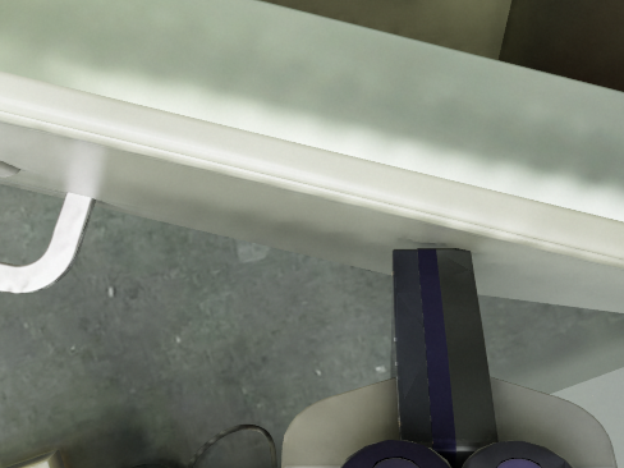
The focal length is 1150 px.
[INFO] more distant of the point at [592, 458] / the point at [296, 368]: point at [296, 368]
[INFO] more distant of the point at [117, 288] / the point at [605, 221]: point at [117, 288]
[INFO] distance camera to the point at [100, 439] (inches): 55
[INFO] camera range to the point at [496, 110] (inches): 4
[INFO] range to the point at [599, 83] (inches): 11
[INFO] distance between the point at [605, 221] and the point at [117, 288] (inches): 52
